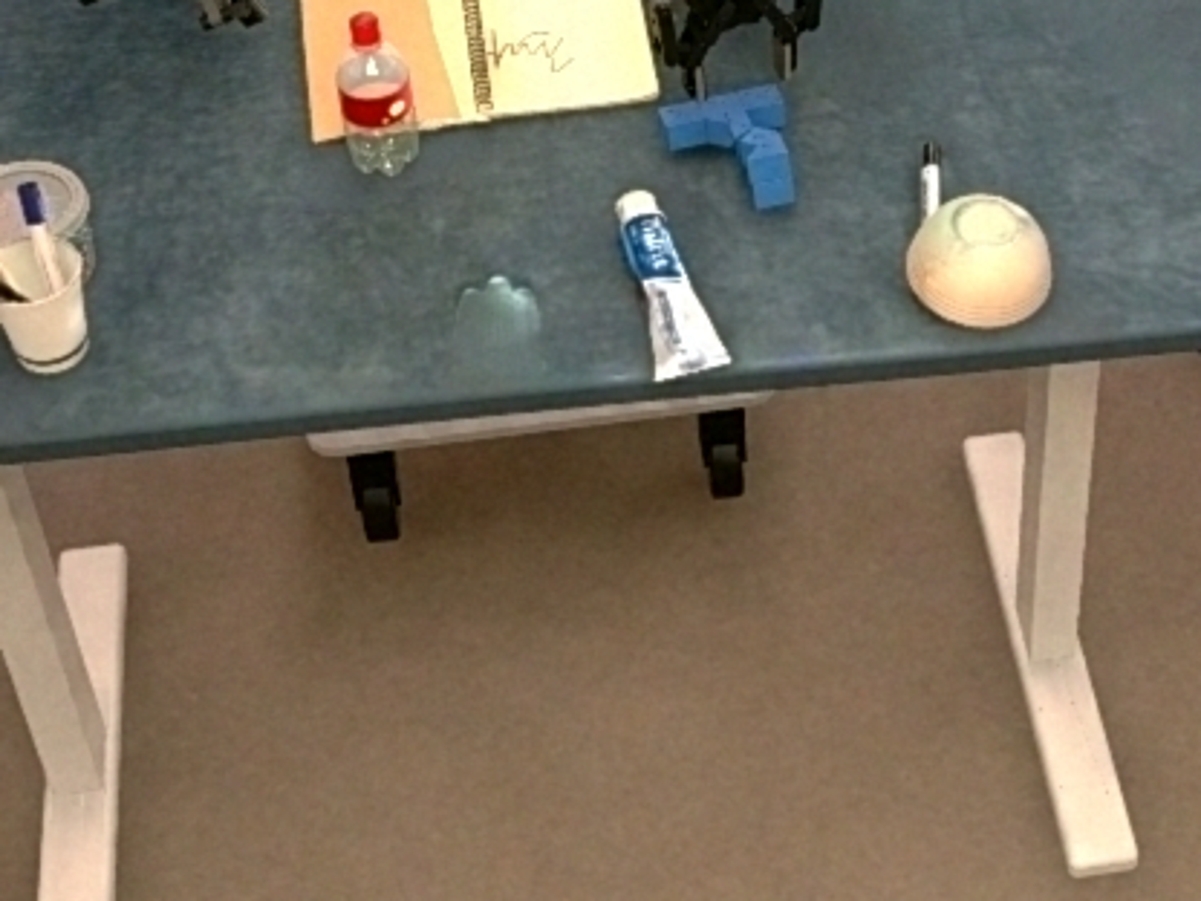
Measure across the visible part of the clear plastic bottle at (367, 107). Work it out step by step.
Real size ≈ 5.6 cm
Edge pixels: (341, 112), (412, 100)
Size in the image = √((412 − 341)² + (112 − 100)²) = 72 px
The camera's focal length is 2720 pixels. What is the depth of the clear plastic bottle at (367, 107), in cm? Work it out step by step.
Distance from the camera = focal length × real size / size in the image = 2720 × 5.6 / 72 = 211.6 cm
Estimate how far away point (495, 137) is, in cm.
222.4
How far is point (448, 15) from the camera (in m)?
2.322
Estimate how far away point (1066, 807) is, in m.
2.738
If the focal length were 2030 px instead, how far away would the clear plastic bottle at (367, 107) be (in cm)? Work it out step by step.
Distance from the camera = focal length × real size / size in the image = 2030 × 5.6 / 72 = 157.9 cm
